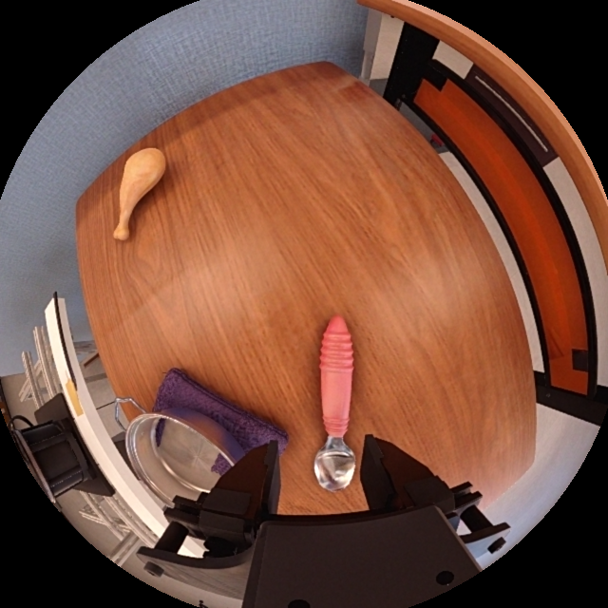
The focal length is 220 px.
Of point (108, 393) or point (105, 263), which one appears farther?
point (108, 393)

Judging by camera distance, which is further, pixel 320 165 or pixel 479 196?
pixel 479 196

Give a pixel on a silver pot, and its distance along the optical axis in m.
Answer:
(184,450), 0.127 m

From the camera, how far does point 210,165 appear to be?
0.15 m

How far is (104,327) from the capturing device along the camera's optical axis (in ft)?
0.50

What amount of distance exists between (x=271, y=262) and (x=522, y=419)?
304mm

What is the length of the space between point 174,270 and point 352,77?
0.29 m

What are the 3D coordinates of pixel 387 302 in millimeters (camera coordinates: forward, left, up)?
(144, -57, 1)

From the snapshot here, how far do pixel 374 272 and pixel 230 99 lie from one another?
0.797 feet

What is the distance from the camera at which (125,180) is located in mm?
127

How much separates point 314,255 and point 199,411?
13.6 cm

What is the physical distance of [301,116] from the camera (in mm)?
155

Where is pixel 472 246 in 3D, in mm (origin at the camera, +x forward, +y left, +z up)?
(143, -141, 48)

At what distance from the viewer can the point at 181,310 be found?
0.15 m

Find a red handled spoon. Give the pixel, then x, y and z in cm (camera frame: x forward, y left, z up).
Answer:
(338,476), at (13.1, -2.6, -13.1)

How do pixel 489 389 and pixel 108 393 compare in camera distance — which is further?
pixel 108 393

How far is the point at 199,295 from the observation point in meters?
0.15

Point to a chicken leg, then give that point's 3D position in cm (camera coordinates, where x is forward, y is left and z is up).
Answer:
[141, 175], at (12.7, 13.6, 10.8)

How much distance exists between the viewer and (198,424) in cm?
11.1

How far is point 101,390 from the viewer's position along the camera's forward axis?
30.75 inches
